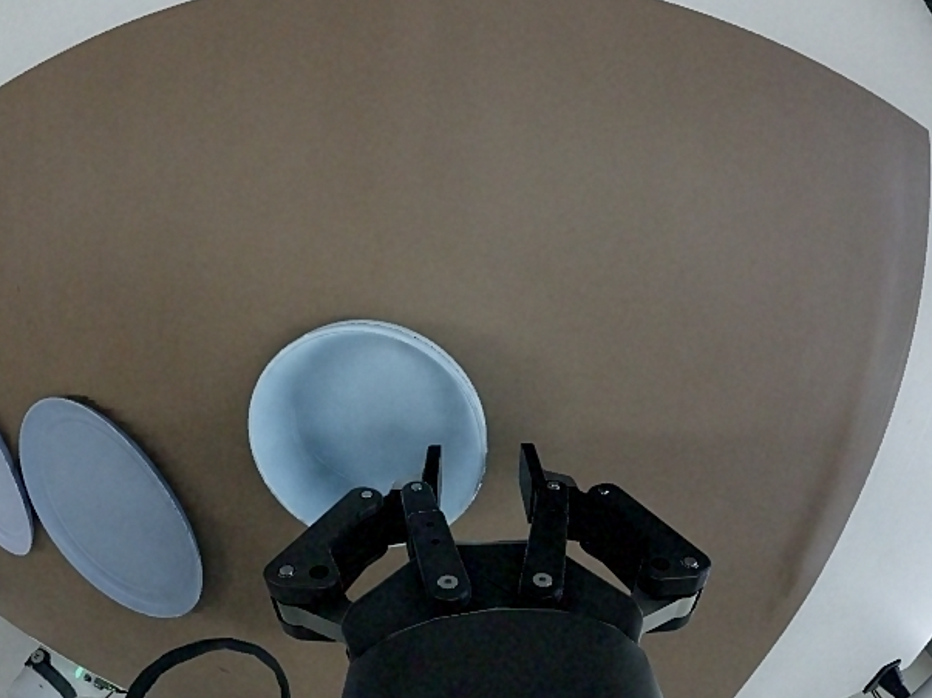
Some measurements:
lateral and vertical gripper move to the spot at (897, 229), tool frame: 31.7 centimetres right, 14.8 centimetres up
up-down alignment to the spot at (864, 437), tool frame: 2.0 centimetres down
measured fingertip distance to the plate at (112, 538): 35.8 centimetres
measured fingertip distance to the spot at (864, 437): 32.2 centimetres
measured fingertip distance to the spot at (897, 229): 35.2 centimetres
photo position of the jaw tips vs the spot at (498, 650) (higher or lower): higher
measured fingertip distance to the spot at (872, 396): 31.7 centimetres
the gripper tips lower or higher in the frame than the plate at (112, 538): higher
